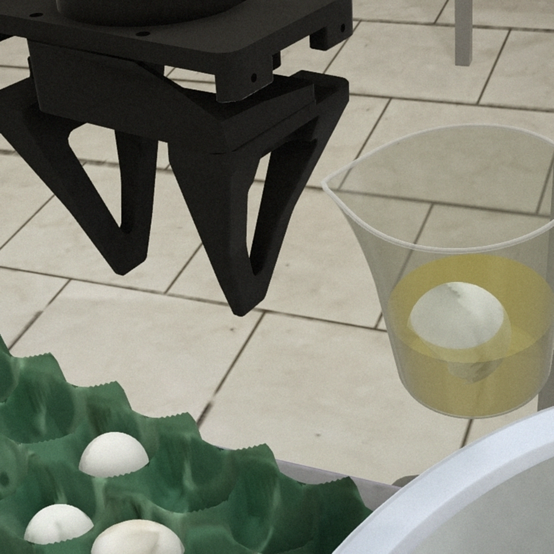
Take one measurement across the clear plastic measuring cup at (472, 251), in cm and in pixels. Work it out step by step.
Real size ~ 13.1 cm
Edges: (423, 129), (533, 398)
Apparent size = sqrt((533 - 423)**2 + (398 - 129)**2) = 291 px
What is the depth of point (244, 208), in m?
0.283
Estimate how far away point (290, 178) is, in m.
0.310
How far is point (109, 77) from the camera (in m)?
0.270
